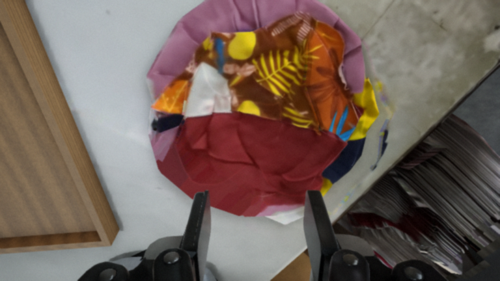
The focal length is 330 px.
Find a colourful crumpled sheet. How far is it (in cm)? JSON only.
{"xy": [217, 79], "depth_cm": 27.3}
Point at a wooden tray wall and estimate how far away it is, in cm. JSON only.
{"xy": [28, 47], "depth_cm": 25.9}
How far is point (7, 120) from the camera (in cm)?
30.3
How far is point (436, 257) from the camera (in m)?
0.564
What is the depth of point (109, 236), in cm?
35.3
